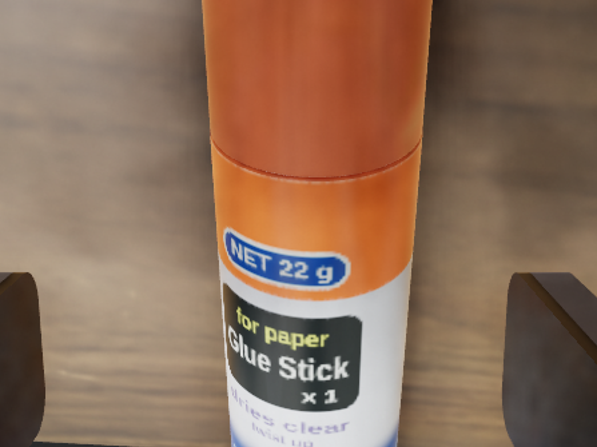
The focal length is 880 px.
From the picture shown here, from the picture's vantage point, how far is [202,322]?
15.1 centimetres

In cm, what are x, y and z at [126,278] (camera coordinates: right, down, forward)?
(-2.9, 0.9, 14.6)

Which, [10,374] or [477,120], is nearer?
[10,374]

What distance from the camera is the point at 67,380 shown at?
0.521ft

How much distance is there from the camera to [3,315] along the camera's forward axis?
0.10 m

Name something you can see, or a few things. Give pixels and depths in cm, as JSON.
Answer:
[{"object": "glue stick", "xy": [329, 368], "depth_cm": 12.0}]

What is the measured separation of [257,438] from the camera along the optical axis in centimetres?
13.1

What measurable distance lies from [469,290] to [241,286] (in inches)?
1.84

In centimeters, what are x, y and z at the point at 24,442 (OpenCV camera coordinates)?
(-3.4, 2.7, 11.0)

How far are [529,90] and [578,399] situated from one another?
5.5 centimetres

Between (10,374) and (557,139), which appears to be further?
(557,139)

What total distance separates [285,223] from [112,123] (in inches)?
1.48

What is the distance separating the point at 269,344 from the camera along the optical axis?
0.391 feet

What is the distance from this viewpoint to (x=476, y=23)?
121 millimetres

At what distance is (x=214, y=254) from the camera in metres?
0.14

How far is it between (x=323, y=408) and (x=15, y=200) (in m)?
0.06

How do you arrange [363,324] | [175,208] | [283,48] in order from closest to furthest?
[283,48], [363,324], [175,208]

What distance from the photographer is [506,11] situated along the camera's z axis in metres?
0.12
